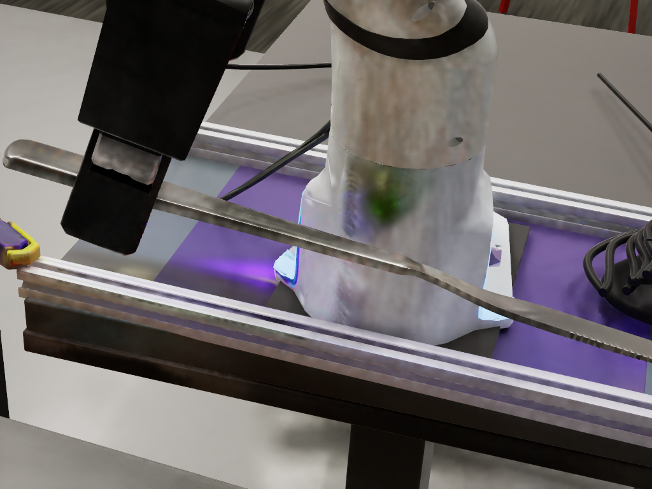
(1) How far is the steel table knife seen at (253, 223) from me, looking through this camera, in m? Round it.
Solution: 0.33
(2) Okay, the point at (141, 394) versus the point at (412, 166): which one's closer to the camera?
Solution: point at (412, 166)
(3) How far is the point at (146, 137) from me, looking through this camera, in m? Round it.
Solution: 0.28
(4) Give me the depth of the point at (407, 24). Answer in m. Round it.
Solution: 0.76
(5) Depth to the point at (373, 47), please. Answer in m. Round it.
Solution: 0.76
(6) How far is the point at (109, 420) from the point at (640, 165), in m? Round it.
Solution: 1.09
